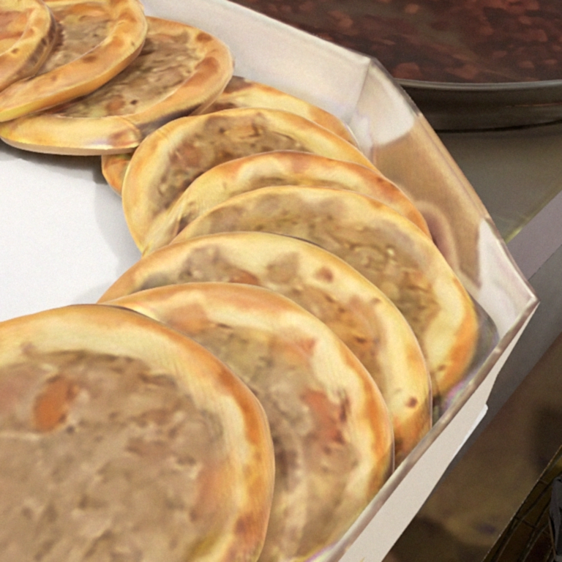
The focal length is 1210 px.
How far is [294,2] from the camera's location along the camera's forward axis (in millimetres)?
606

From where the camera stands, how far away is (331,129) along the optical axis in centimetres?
48.8

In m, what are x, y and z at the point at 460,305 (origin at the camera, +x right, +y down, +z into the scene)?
(0.057, 0.008, 0.382)

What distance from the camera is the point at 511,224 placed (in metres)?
0.496

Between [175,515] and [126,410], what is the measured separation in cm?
3.2

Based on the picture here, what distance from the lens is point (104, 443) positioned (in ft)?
0.982

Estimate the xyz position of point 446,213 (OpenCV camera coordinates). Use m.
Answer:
(0.058, -0.024, 0.422)

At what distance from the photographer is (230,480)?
0.293 metres

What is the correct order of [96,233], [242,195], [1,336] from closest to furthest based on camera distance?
[1,336] → [242,195] → [96,233]

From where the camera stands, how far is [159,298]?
33.7 centimetres

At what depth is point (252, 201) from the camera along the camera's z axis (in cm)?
39.6

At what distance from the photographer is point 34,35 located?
0.459m

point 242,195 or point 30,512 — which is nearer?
point 30,512

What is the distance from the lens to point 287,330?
336 millimetres

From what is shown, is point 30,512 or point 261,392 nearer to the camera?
point 30,512

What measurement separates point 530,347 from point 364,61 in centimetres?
22.8

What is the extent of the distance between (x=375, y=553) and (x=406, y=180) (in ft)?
0.573

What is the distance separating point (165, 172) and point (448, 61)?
0.201 m

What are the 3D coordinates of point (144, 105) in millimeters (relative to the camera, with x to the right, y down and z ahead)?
(-52, -66, 458)

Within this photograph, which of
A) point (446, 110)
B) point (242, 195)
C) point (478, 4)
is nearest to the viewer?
point (242, 195)

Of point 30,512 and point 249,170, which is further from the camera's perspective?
point 249,170

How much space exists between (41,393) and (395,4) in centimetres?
38.8

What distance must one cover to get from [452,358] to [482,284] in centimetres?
3.6
